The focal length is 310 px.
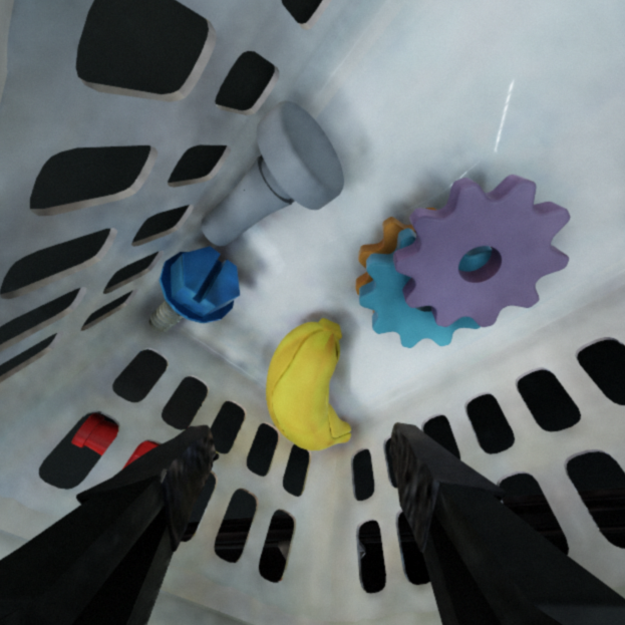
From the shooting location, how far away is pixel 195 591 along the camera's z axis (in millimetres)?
120

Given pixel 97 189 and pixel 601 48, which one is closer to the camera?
pixel 601 48

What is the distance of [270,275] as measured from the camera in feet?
0.478

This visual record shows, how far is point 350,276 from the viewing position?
140mm

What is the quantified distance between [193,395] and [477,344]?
7.06 inches

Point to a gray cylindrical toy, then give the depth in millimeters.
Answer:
[284,177], 91 millimeters

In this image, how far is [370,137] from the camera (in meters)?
0.110

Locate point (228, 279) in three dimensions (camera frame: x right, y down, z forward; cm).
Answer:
(-3.6, -1.4, 13.2)

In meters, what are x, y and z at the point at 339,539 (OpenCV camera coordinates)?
(0.014, 0.119, 0.161)

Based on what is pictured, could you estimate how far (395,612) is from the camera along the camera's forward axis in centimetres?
12.5

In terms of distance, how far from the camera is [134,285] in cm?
13.0

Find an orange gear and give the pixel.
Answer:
(390, 244)

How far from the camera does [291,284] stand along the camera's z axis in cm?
14.7

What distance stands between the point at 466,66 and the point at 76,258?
0.618 ft

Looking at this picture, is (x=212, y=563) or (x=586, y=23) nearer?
(x=586, y=23)

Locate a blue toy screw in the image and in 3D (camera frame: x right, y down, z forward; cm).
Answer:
(195, 287), at (-4.5, -1.0, 12.0)

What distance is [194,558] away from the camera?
12.6 cm

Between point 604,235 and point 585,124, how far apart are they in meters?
0.043

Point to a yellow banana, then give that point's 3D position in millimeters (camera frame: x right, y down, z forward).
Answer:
[286, 403], at (-12, 43, 147)

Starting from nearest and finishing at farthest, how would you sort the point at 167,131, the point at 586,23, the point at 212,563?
the point at 167,131, the point at 586,23, the point at 212,563
